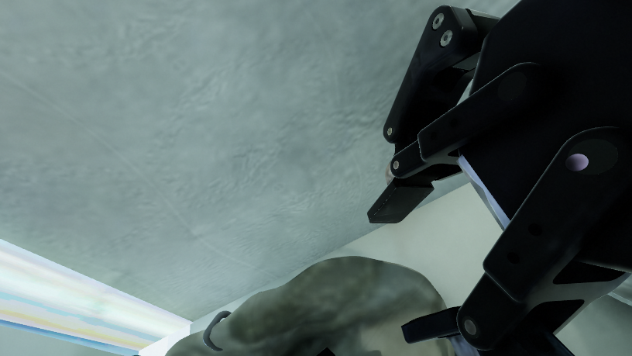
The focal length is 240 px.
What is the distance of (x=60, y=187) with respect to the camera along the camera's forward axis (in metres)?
0.123

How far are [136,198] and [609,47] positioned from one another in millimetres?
195

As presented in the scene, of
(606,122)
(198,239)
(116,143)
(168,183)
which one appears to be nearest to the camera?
(606,122)

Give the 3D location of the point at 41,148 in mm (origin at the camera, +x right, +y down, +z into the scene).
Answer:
(-133, -14, 110)

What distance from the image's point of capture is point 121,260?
0.166m

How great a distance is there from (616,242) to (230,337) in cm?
16.0

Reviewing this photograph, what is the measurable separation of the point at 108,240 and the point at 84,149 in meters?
0.070

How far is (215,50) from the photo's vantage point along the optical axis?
0.362 feet

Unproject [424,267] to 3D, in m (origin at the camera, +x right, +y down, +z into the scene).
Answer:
(0.088, 0.074, 0.203)

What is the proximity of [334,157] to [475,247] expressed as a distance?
0.455ft

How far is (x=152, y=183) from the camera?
0.138 meters

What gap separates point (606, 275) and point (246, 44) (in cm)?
14.8

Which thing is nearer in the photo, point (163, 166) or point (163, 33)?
point (163, 33)

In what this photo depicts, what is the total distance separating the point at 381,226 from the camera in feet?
0.792

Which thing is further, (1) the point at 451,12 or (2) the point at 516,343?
(1) the point at 451,12

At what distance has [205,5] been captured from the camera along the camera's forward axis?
0.327ft

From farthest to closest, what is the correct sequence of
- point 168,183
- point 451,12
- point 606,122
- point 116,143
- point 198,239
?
point 198,239 → point 168,183 → point 116,143 → point 451,12 → point 606,122

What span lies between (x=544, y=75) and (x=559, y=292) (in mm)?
54

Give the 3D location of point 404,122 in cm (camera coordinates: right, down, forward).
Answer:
(4.2, -2.7, 11.9)

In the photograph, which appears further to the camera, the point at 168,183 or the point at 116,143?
the point at 168,183

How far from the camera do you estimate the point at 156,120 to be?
0.391 feet

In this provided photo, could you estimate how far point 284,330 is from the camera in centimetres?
14.5

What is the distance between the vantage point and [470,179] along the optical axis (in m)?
0.087
